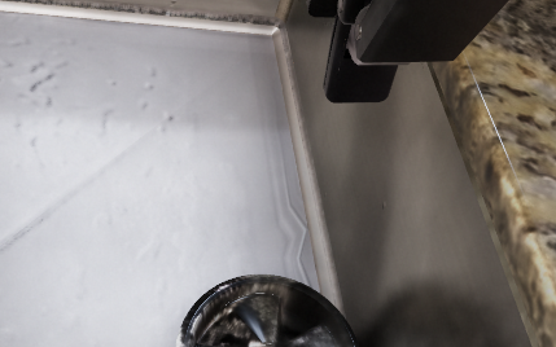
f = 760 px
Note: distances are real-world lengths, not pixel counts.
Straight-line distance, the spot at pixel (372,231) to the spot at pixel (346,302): 1.8 in.
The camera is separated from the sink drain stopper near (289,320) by 13.9 in.
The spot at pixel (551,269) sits 8.9 in from the camera.
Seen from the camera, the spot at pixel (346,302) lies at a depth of 14.5 in.
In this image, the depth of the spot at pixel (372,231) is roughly 13.5 in.
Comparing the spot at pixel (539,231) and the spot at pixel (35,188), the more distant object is the spot at pixel (35,188).
